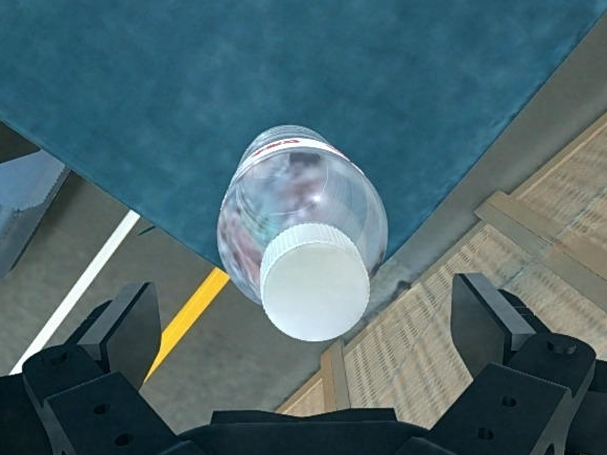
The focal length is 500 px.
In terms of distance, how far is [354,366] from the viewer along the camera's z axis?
1082 mm

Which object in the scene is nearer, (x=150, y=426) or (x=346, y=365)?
(x=150, y=426)

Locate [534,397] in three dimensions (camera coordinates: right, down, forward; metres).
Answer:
(0.035, 0.026, 0.078)

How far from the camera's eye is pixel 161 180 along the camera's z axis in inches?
13.63

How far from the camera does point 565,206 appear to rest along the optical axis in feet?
2.96

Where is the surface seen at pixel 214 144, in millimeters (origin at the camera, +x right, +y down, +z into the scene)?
(-61, -57, 339)

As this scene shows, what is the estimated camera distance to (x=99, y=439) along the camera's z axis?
0.07m

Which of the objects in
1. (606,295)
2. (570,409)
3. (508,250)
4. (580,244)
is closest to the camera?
(570,409)

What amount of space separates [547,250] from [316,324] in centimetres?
80.5

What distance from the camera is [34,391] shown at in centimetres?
9.0

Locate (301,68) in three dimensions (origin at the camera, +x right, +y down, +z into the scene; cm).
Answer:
(-0.2, -10.4, 32.4)

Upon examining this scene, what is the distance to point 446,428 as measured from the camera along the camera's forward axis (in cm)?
7.2

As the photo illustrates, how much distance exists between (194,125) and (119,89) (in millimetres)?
55

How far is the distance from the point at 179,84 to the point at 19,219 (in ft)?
2.25

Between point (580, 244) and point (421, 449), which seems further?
point (580, 244)

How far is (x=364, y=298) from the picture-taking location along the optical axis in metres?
0.15

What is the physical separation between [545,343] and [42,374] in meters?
0.10

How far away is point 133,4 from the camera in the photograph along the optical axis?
0.31m

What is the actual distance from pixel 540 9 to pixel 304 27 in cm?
14.8

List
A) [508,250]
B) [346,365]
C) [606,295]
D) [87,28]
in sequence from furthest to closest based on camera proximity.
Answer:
1. [346,365]
2. [508,250]
3. [606,295]
4. [87,28]

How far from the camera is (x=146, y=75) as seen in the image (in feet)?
1.06

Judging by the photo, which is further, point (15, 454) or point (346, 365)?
point (346, 365)

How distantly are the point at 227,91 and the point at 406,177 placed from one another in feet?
0.44
